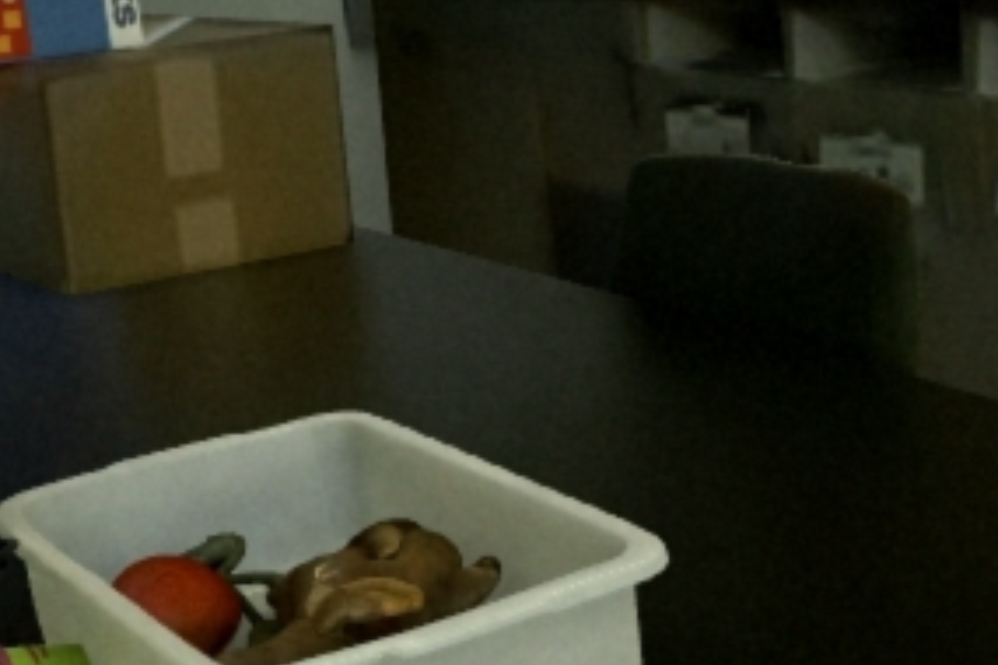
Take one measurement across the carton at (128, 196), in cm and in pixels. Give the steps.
Real size ≈ 26.7 cm
Opposite edges: (110, 49), (139, 283)
Size in the image = √((139 − 110)² + (283 − 49)²) = 236 px
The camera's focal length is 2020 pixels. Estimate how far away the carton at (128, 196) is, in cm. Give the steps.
Distance from the camera = focal length × real size / size in the image = 2020 × 26.7 / 236 = 228.5 cm
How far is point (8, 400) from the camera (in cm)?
187.1
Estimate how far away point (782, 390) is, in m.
1.675
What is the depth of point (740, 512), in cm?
139.4
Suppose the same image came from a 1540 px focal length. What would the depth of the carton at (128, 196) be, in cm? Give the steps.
Distance from the camera = focal length × real size / size in the image = 1540 × 26.7 / 236 = 174.2 cm
